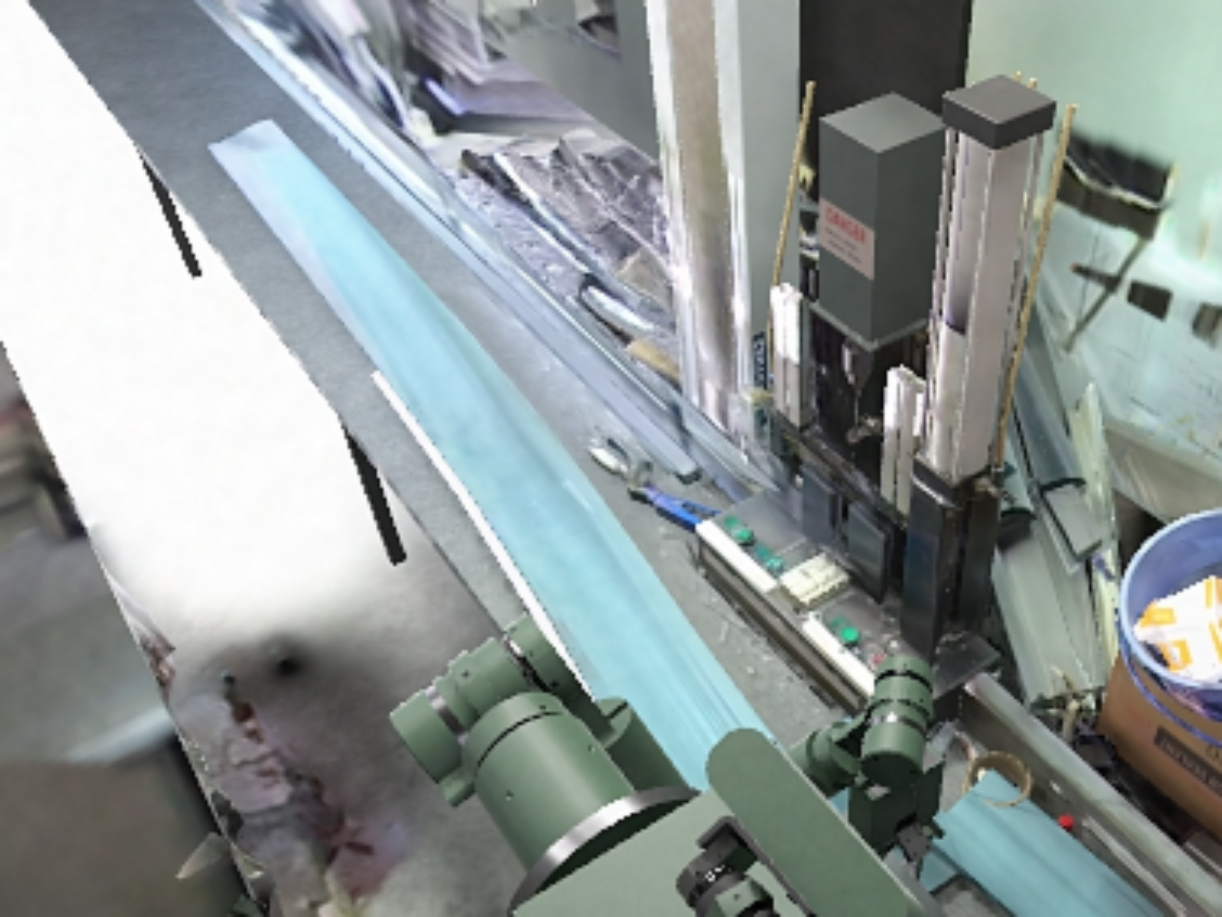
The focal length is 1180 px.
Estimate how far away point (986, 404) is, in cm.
125.9
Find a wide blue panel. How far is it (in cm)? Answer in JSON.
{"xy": [635, 664], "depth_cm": 160.7}
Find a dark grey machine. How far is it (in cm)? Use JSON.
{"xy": [895, 265], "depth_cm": 131.9}
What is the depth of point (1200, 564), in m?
1.386
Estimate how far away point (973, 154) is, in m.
1.061
